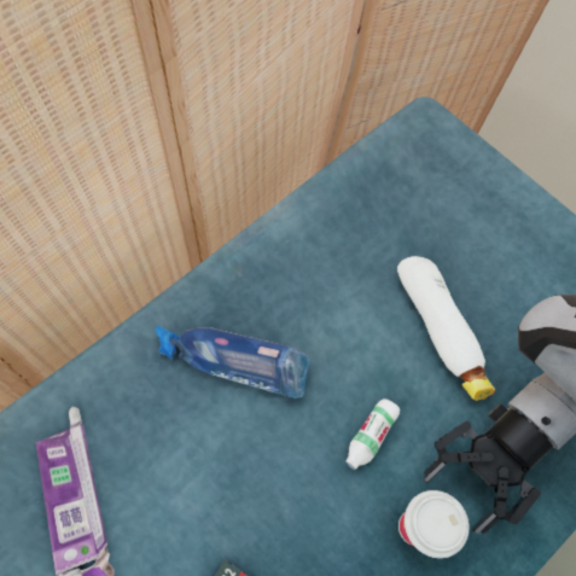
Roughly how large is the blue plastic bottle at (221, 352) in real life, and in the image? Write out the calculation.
True span: about 22.7 cm
Edges: (171, 338), (306, 376)
Span in pixels = sqrt((306 - 171)^2 + (376 - 338)^2) = 140 px
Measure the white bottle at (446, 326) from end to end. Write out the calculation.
True span: about 22.6 cm
Edges: (410, 257), (474, 378)
Span in pixels = sqrt((474 - 410)^2 + (378 - 257)^2) = 137 px
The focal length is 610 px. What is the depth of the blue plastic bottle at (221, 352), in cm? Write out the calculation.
Distance from the camera = focal length * true span / span in pixels = 610 * 22.7 / 140 = 98.9 cm
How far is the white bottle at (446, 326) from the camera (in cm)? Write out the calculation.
Distance from the camera = focal length * true span / span in pixels = 610 * 22.6 / 137 = 100.6 cm
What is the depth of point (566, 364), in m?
0.739
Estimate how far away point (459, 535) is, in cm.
80.6
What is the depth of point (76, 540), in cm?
89.2
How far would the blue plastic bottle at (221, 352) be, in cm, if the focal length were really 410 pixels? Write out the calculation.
Distance from the camera = focal length * true span / span in pixels = 410 * 22.7 / 140 = 66.5 cm
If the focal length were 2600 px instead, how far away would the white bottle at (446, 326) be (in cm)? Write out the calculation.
Distance from the camera = focal length * true span / span in pixels = 2600 * 22.6 / 137 = 428.9 cm
